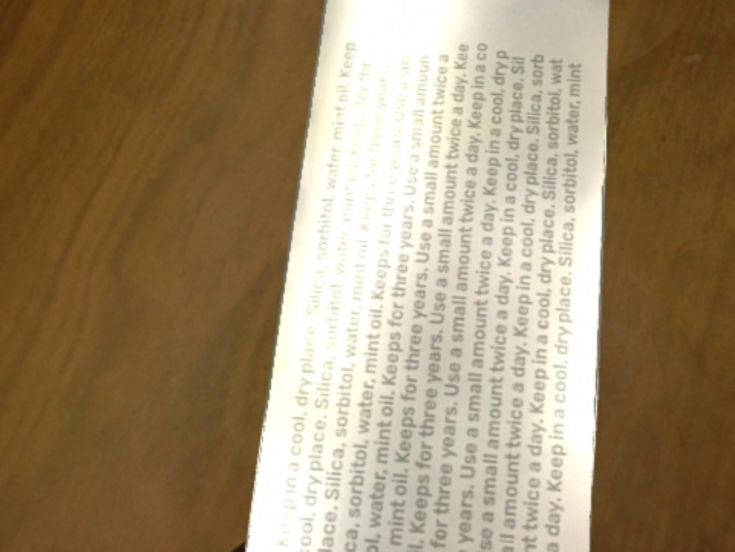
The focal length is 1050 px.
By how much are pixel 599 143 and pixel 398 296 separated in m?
0.036

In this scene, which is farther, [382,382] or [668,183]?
[668,183]

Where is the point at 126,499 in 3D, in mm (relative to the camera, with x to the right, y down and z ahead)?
(-72, 66, 314)

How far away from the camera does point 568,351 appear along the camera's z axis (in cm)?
13.4

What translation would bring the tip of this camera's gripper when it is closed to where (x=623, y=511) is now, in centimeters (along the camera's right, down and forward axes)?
(7.0, 3.7, 17.5)

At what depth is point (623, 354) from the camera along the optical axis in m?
0.328

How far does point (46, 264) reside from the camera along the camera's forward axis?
339 millimetres

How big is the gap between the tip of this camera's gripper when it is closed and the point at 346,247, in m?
0.038

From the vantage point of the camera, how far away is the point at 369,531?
128 mm

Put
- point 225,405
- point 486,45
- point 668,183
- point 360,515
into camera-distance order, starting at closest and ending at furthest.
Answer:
point 360,515
point 486,45
point 225,405
point 668,183

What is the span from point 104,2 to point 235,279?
11.5 centimetres

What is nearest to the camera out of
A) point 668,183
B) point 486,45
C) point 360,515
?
point 360,515

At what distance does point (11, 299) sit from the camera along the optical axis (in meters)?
0.335

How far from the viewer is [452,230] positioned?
141 millimetres

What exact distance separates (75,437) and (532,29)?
8.64 inches

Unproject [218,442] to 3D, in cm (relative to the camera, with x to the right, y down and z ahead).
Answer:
(-4.5, 5.0, 31.9)

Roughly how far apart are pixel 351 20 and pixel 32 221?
0.718 ft

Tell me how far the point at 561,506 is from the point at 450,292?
0.031 m

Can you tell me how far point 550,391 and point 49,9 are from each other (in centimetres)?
29.4

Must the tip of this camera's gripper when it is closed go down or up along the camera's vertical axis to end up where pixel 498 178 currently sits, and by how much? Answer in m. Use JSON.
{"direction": "up", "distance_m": 0.046}

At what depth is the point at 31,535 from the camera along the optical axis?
1.018 ft

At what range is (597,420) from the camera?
32.1 centimetres

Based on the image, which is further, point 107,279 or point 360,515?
point 107,279

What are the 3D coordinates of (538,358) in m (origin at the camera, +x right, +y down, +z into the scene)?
(0.022, 0.011, 0.134)

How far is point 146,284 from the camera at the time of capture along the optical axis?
1.104 feet

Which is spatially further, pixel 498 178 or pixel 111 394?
pixel 111 394

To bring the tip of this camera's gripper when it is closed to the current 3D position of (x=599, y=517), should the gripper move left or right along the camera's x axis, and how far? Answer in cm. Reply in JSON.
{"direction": "right", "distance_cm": 6.3}
